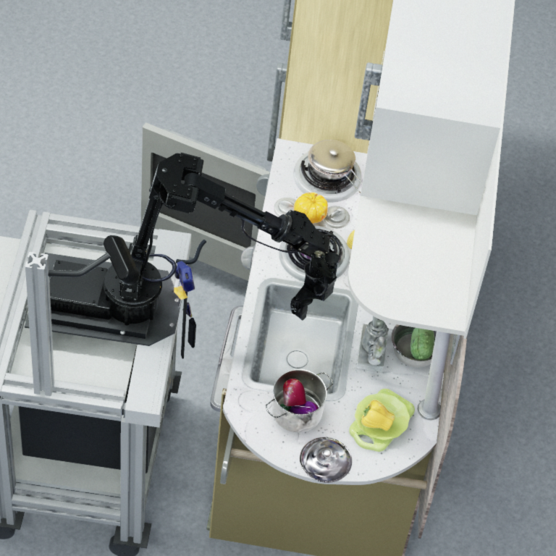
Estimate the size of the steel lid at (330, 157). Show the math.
True size ≈ 8.8 cm
Edge pixels: (310, 157), (355, 157)
Size in pixels = 355 − 310 = 45 px
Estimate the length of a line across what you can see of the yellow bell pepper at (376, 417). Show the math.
True size ≈ 5.3 cm
Edge pixels: (364, 410), (390, 425)
Size in pixels = √((390 − 364)² + (425 − 410)²) = 30 px
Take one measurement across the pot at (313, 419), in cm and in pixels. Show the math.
True size ≈ 11.0 cm
Edge pixels: (287, 429), (308, 370)
Size in pixels = √((308 − 287)² + (429 − 370)²) = 63 px
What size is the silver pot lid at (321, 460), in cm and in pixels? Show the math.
True size ≈ 9.2 cm
Edge pixels: (299, 460), (352, 460)
Size in pixels = 352 − 299 = 53 px
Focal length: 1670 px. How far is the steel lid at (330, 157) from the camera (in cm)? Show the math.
Distance from the camera = focal length × true size / size in pixels = 1670 × 8.8 / 45 = 326.6 cm
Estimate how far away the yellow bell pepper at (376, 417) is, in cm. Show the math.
Distance from the camera = focal length × true size / size in pixels = 1670 × 5.3 / 30 = 295.0 cm
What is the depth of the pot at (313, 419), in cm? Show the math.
Distance from the camera = focal length × true size / size in pixels = 1670 × 11.0 / 63 = 291.6 cm
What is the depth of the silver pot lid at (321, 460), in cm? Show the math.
Distance from the camera = focal length × true size / size in pixels = 1670 × 9.2 / 53 = 289.9 cm
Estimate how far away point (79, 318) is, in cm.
297.5
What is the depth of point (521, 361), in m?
3.734
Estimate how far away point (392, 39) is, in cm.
281.4
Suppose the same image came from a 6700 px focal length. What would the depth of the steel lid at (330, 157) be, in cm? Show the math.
Distance from the camera = focal length × true size / size in pixels = 6700 × 8.8 / 45 = 1310.2 cm
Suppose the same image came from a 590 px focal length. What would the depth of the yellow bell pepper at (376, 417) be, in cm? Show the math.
Distance from the camera = focal length × true size / size in pixels = 590 × 5.3 / 30 = 104.2 cm
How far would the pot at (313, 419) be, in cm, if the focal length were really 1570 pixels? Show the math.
Distance from the camera = focal length × true size / size in pixels = 1570 × 11.0 / 63 = 274.1 cm
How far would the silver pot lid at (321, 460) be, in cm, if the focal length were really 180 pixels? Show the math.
Distance from the camera = focal length × true size / size in pixels = 180 × 9.2 / 53 = 31.2 cm
